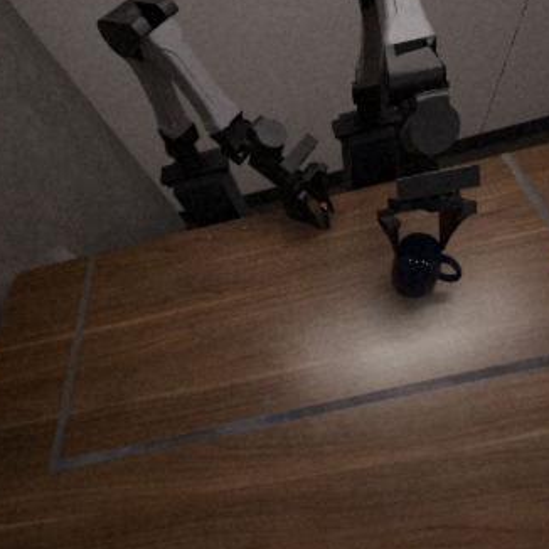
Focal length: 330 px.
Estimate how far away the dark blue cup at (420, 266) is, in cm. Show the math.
Real size ≈ 11.2 cm
Opposite edges: (395, 289), (441, 249)
Size in the image = √((441 - 395)² + (289 - 249)²) = 61 px
Distance = focal length × real size / size in the image = 330 × 11.2 / 61 = 60.6 cm
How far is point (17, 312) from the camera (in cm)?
80.9
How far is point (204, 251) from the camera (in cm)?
79.5
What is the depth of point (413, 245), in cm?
55.7
